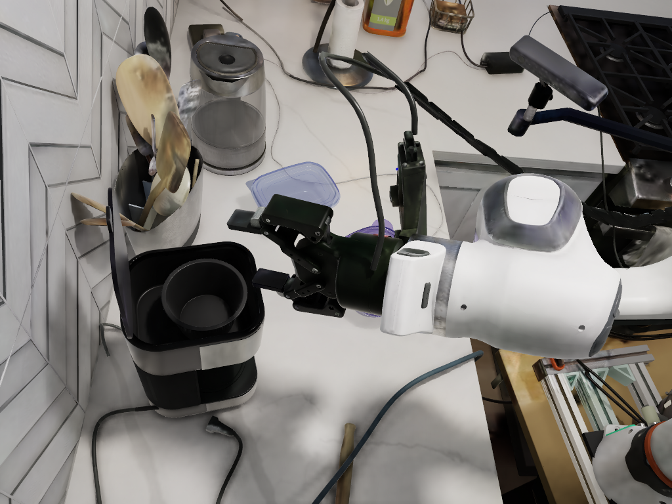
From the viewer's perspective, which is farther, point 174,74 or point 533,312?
point 174,74

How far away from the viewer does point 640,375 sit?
1172 mm

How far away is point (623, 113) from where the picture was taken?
1391 millimetres

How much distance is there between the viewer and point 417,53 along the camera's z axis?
4.775ft

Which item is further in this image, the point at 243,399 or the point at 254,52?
the point at 254,52

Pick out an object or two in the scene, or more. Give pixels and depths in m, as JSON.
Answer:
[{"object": "wooden spatula", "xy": [172, 176], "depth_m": 0.786}, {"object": "clear container", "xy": [235, 105], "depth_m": 0.958}]

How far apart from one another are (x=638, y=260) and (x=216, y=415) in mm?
1241

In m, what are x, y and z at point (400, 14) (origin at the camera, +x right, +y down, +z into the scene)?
(0.174, -0.641, 1.427)

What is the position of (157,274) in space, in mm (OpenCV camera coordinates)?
(-239, 30, 708)

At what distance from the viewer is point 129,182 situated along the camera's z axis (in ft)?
2.945

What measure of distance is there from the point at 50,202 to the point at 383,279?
40.9cm

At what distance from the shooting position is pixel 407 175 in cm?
47.7

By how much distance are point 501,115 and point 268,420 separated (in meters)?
0.969

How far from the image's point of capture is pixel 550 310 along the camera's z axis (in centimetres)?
41.2

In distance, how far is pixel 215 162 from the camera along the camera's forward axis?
42.07 inches

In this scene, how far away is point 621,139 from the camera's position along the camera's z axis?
1.374 meters

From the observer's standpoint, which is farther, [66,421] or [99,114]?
[99,114]

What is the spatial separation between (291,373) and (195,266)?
284mm
